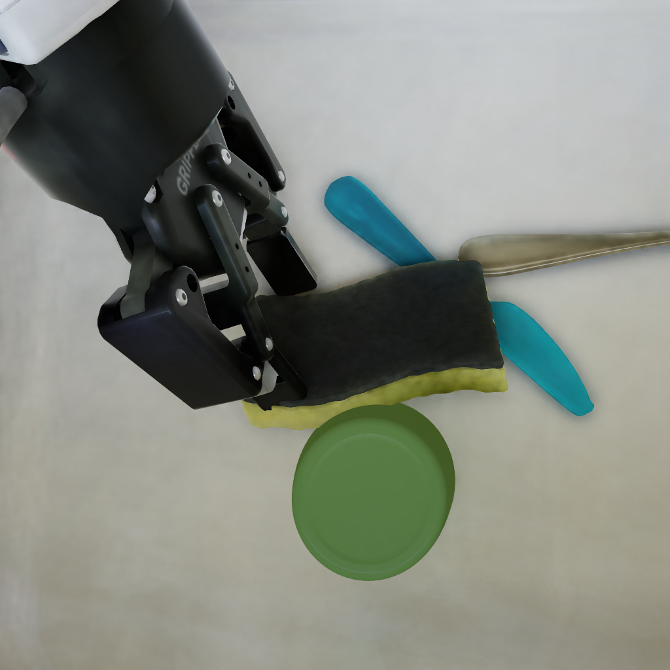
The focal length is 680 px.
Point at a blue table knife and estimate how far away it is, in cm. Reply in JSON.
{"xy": [540, 347], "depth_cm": 33.5}
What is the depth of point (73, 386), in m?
0.36
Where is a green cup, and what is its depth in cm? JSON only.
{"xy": [386, 472], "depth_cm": 25.1}
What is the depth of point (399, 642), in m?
0.33
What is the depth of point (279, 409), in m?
0.29
